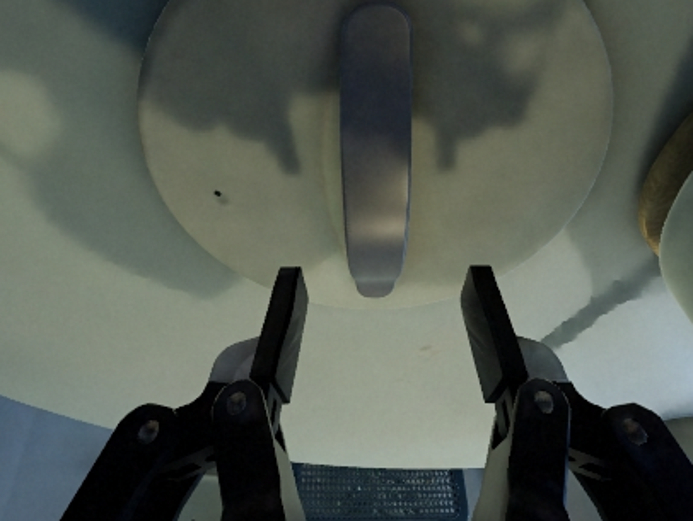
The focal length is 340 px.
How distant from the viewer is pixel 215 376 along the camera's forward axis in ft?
0.327

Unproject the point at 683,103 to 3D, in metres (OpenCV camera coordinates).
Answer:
(0.146, -0.068, 0.124)

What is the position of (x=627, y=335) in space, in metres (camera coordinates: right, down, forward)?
(0.246, 0.060, 0.282)

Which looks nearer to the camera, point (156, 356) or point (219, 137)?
point (219, 137)

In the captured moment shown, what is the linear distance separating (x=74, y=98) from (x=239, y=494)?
162mm

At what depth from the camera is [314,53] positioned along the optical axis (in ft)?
0.348

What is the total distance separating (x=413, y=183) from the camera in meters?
0.145

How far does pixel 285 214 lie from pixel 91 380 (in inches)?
14.04

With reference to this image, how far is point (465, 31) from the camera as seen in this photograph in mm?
96

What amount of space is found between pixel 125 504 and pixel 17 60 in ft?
0.526

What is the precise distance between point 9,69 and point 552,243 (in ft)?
0.900

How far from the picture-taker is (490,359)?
3.85 inches

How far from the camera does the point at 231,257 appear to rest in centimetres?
19.6

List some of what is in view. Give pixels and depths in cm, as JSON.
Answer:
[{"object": "cream saucepan lid", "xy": [417, 118], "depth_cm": 12.1}]

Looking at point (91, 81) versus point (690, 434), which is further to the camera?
point (690, 434)

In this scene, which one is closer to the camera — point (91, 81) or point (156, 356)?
point (91, 81)

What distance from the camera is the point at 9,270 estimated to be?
248mm

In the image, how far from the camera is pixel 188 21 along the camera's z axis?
102mm
